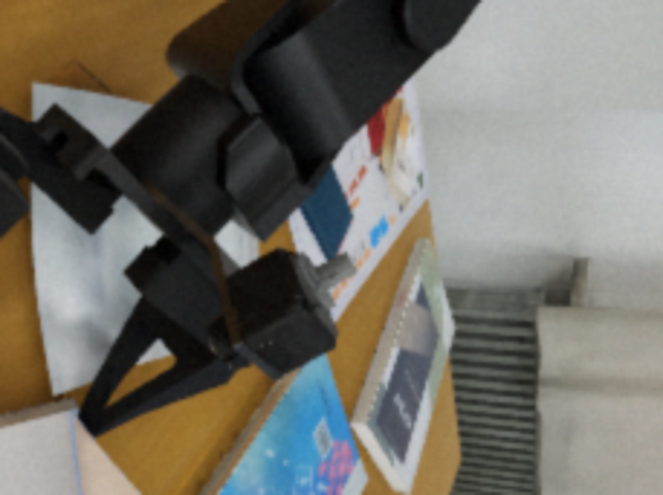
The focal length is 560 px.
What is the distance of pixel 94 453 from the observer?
0.205 metres

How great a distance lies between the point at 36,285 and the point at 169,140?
9.9 cm

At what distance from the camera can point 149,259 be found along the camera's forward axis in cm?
20.4

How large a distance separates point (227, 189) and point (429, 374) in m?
0.562

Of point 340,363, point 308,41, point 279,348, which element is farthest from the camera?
point 340,363

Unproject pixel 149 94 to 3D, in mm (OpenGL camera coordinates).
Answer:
(-104, 87, -301)

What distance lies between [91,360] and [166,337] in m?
0.047

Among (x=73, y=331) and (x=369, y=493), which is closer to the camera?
(x=73, y=331)

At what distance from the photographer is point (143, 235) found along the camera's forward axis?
0.958 ft

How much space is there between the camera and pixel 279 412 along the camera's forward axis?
40.1 cm

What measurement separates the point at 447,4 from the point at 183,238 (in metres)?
0.147

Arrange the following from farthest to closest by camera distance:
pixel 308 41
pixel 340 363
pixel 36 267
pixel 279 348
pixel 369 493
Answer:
1. pixel 369 493
2. pixel 340 363
3. pixel 36 267
4. pixel 308 41
5. pixel 279 348

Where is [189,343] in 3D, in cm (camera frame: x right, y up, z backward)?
(-6.4, -4.1, -24.3)

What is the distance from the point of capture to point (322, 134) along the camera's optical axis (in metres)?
0.231

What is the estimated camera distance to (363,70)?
0.227 m

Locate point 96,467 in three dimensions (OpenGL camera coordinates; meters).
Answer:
(-0.098, -0.085, -0.203)

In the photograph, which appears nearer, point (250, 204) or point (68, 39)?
point (250, 204)

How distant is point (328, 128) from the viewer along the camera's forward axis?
0.755 ft

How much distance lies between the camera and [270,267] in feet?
0.512

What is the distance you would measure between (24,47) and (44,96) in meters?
0.027

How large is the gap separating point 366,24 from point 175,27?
0.151 metres

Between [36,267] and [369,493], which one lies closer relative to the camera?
[36,267]

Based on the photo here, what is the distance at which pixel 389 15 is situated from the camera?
224 mm
